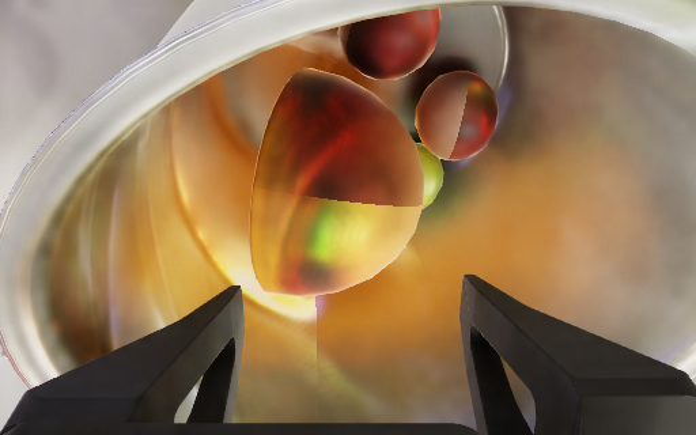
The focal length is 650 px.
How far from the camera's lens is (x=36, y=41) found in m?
0.200

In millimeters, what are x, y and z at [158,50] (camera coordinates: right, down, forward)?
(-26, -23, 89)

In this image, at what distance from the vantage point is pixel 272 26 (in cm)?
9.0

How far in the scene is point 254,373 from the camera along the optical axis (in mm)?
211

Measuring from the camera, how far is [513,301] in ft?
0.464

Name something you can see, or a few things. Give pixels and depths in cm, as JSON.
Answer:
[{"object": "small reddish-brown fruit", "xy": [445, 112], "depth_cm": 20.6}]

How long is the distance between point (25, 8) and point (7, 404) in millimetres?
242

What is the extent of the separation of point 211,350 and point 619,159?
12.9 cm

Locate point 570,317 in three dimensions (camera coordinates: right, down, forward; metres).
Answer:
(0.071, 0.032, 0.209)

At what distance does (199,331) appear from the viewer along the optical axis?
0.130 meters

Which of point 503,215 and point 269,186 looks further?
point 503,215

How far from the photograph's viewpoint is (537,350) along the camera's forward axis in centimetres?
11.2

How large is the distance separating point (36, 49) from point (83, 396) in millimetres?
142

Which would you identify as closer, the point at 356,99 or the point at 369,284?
the point at 356,99

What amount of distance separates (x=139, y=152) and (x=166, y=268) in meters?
0.038

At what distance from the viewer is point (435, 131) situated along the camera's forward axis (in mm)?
210

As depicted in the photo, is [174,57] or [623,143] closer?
[174,57]

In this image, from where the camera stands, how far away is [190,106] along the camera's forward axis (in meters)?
0.207
